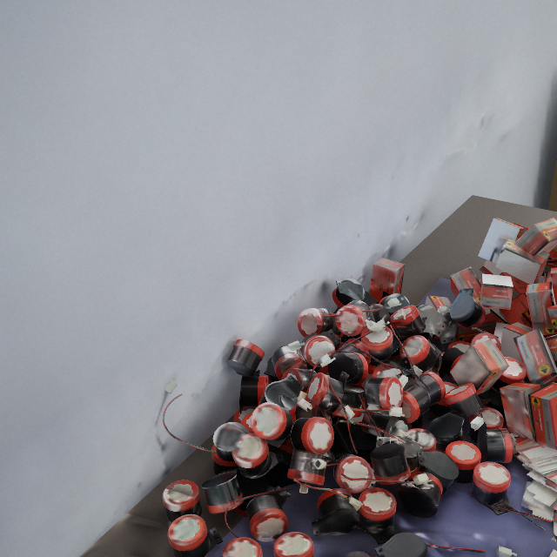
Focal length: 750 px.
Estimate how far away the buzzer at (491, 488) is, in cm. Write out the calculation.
Real span ~ 6.8 cm
Endpoints: (489, 462), (493, 510)
Apparent span = sqrt((493 - 489)**2 + (510 - 462)**2) = 48 px
Depth = focal length * real span / apparent span = 750 * 6.8 / 48 = 106.2 cm
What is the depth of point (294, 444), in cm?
106.9
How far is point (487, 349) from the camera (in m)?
1.21
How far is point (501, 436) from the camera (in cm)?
113.5
